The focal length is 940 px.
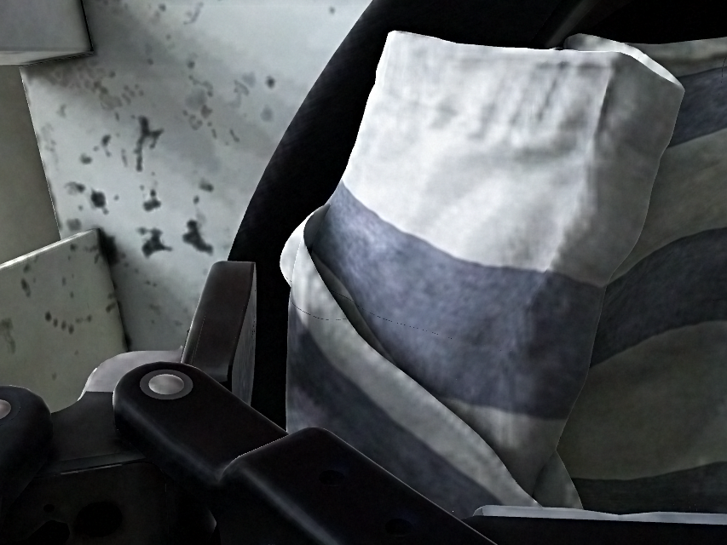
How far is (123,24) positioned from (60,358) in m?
0.110

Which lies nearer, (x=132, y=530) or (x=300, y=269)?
(x=132, y=530)

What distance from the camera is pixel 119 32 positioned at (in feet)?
1.008

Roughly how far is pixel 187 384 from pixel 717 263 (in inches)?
4.54

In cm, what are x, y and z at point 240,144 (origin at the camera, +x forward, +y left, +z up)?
(31.0, 4.0, 4.2)

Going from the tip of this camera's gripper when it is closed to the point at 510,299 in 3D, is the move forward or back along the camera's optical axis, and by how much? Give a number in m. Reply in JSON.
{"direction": "back", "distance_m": 0.021}

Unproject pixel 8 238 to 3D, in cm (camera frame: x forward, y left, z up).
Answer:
(40.8, 15.4, 1.5)

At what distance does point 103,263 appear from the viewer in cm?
32.5

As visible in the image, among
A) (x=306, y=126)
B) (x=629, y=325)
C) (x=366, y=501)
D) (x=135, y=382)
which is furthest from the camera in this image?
(x=629, y=325)

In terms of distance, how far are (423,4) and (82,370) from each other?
0.193 meters

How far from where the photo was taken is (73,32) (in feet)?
0.984

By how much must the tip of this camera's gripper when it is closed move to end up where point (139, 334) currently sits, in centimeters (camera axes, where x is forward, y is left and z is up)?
(16.2, 10.4, -1.8)

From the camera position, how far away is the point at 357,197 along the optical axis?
0.160 metres

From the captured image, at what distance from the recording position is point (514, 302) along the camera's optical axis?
15.0 cm

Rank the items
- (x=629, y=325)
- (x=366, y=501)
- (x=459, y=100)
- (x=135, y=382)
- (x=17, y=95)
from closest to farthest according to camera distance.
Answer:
(x=366, y=501) → (x=135, y=382) → (x=459, y=100) → (x=629, y=325) → (x=17, y=95)

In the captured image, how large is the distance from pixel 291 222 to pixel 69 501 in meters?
0.085

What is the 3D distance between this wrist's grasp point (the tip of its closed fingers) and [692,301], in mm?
43

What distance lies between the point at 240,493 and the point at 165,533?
26mm

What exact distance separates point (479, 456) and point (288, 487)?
0.067m

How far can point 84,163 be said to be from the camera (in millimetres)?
321

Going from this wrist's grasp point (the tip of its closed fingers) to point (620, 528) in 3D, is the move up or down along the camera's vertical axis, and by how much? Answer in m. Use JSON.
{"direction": "down", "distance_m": 0.022}

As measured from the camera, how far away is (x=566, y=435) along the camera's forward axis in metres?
0.200

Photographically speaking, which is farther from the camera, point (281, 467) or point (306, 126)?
point (306, 126)

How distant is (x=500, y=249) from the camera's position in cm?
14.8

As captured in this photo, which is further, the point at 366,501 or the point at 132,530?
the point at 132,530

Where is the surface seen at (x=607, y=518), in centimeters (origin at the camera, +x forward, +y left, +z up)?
(9.9, -2.5, -2.6)

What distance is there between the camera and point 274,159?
0.560ft
